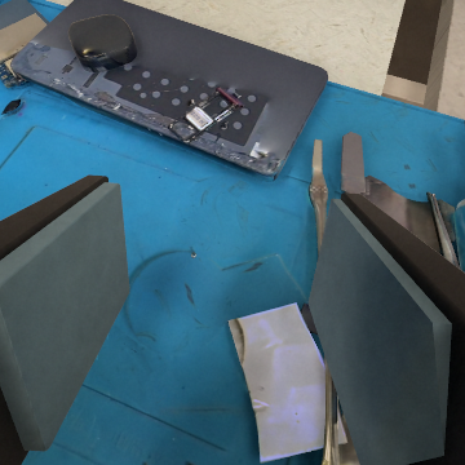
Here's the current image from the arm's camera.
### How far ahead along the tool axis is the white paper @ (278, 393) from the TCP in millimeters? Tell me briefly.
About 12 mm.

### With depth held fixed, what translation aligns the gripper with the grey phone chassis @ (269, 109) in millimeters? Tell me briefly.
Roughly 20 mm right and 23 mm up.

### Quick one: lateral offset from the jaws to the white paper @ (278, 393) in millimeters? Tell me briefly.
For the white paper @ (278, 393): 19 mm right.

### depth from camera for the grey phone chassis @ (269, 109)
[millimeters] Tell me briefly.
Roughly 158 mm from the viewpoint.

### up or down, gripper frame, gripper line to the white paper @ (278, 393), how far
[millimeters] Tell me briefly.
It's 65 mm down.

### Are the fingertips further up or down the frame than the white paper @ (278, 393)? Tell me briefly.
The fingertips are further up in the frame.

